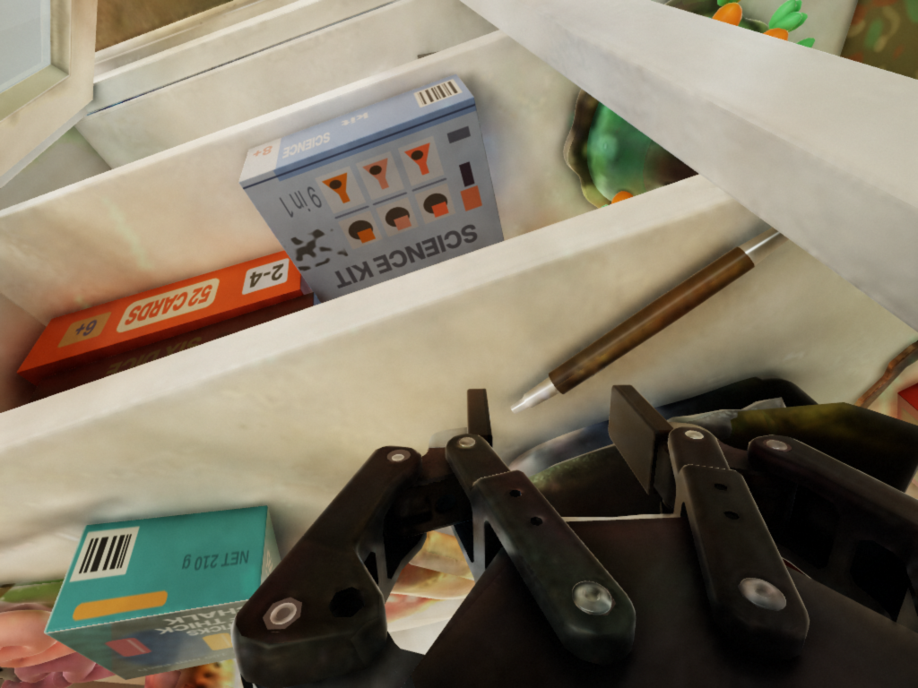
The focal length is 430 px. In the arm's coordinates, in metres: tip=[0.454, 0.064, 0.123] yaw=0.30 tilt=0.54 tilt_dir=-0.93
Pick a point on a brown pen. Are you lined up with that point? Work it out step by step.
Brown pen: pixel (709, 284)
Where the gripper would land: (520, 349)
Error right in the picture ~ 0.071 m
Error up in the picture ~ 0.029 m
Picture right, in the arm's axes = (cos(yaw), sin(yaw)) = (cos(0.30), sin(0.30)) = (0.955, 0.296)
Picture up, in the arm's axes = (-sin(yaw), cos(yaw)) = (-0.296, 0.955)
Move = error right * picture right + error up * picture up = 0.071 * (0.955, 0.296) + 0.029 * (-0.296, 0.955) = (0.059, 0.049) m
Target = tip + move = (0.454, 0.064) + (0.059, 0.049) = (0.513, 0.113) m
Distance to move = sqrt(0.059**2 + 0.049**2) = 0.077 m
Lined up (within 0.02 m)? 0.077 >= 0.02, so no
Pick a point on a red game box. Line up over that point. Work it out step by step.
Red game box: pixel (146, 304)
Where the gripper would land: (520, 349)
Error right in the picture ~ -0.290 m
Error up in the picture ~ -0.132 m, ignoring height (the point only appears above the landing spot because of the viewpoint)
Picture right, in the arm's axes = (cos(yaw), sin(yaw)) = (cos(0.30), sin(0.30)) = (0.955, 0.296)
Picture up, in the arm's axes = (-sin(yaw), cos(yaw)) = (-0.296, 0.955)
Move = error right * picture right + error up * picture up = -0.290 * (0.955, 0.296) + (-0.132) * (-0.296, 0.955) = (-0.238, -0.212) m
Target = tip + move = (0.454, 0.064) + (-0.238, -0.212) = (0.216, -0.148) m
Distance to move = sqrt((-0.238)**2 + (-0.212)**2) = 0.319 m
Lined up already (within 0.02 m)? 0.319 >= 0.02, so no
